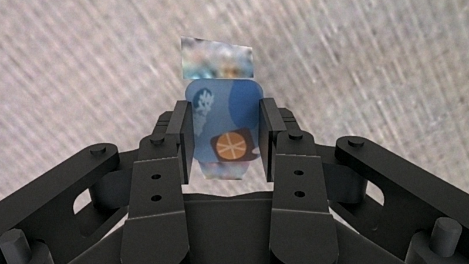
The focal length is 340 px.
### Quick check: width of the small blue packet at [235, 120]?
Around 2.9 centimetres

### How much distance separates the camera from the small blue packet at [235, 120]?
Around 15.2 centimetres

